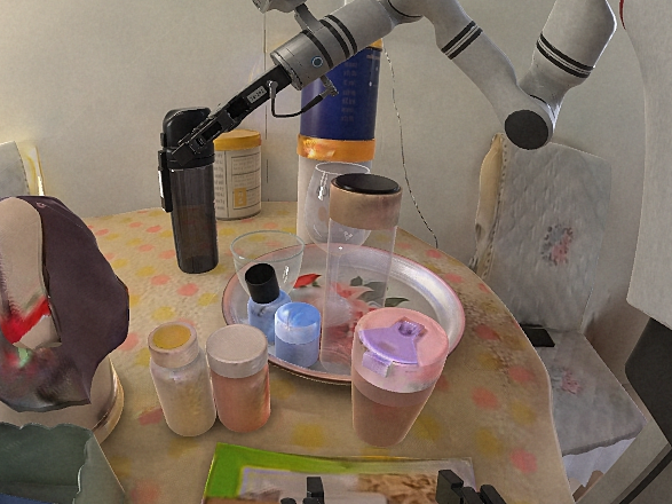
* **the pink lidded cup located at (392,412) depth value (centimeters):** 29.4
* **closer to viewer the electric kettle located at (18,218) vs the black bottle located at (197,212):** electric kettle
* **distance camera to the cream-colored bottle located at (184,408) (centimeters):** 31.4
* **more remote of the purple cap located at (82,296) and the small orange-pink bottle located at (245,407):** small orange-pink bottle
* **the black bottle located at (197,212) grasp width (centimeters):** 6.8
